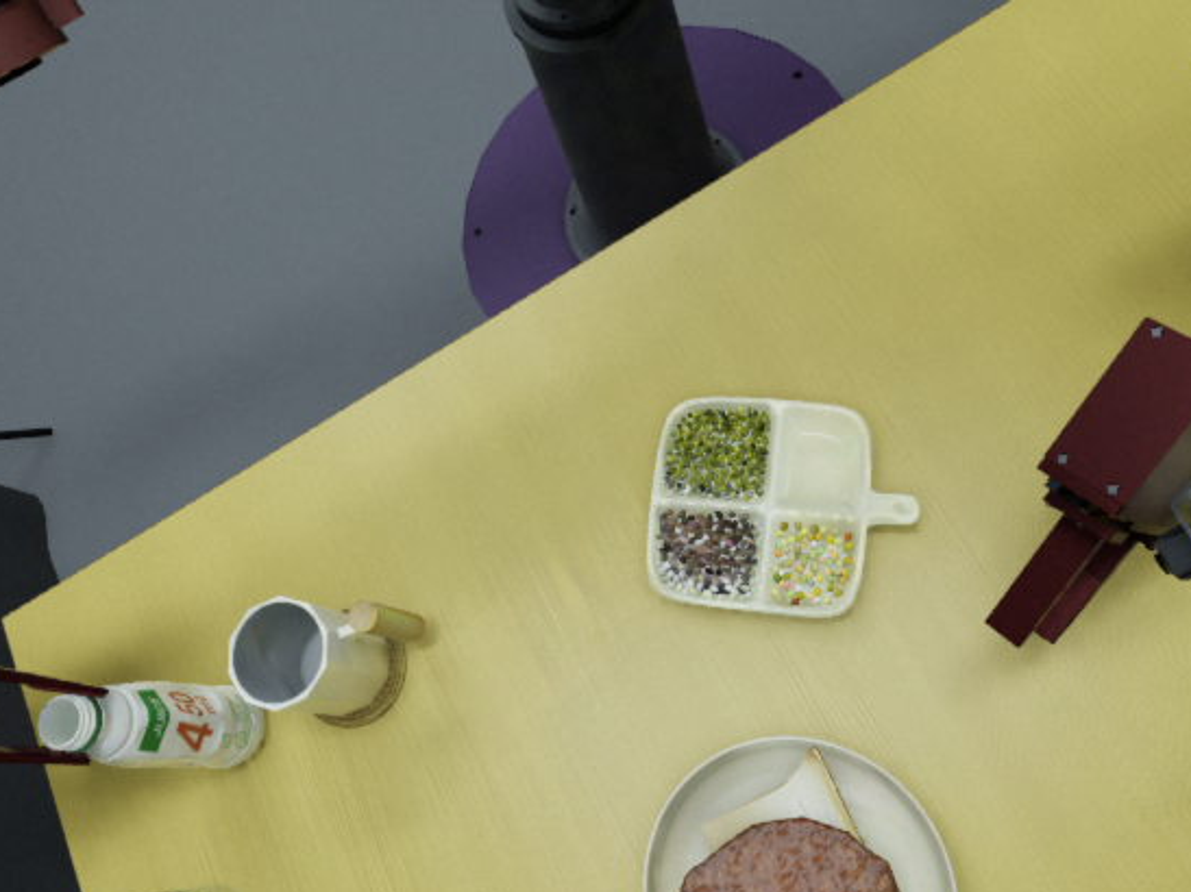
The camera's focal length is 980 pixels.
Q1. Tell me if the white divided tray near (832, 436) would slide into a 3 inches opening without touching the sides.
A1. No.

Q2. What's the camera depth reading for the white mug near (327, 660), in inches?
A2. Roughly 27.7 inches.

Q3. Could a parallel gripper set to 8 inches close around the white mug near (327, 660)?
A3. Yes.

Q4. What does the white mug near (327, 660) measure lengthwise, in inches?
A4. Roughly 4.9 inches.

